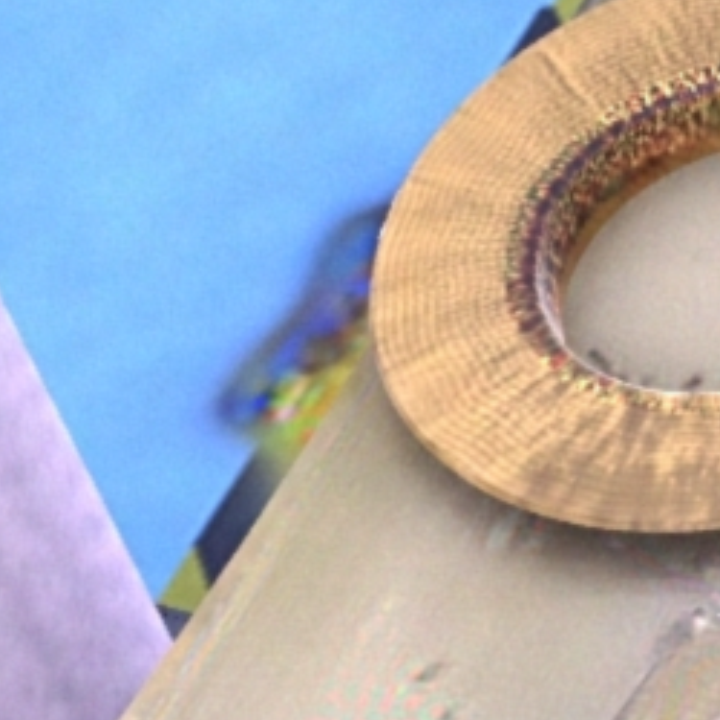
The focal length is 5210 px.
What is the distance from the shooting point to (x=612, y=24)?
0.96 m

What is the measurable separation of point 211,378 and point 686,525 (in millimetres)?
1220

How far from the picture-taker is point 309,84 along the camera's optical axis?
2189 millimetres

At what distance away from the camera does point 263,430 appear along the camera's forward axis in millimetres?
2065

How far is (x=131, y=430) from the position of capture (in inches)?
82.11

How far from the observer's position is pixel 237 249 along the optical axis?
213.7 cm

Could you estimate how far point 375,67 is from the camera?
86.00 inches

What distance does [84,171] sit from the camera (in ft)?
7.20

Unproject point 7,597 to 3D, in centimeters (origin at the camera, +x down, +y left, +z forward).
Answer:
(5.3, 7.8, 115.6)

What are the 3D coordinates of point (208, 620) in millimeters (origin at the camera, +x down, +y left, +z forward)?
(46, 27, 916)

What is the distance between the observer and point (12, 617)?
3.804ft

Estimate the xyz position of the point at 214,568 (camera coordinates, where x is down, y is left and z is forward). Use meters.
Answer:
(0.081, 0.056, 2.024)

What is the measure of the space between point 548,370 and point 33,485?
0.28 m

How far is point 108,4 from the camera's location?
225.9cm
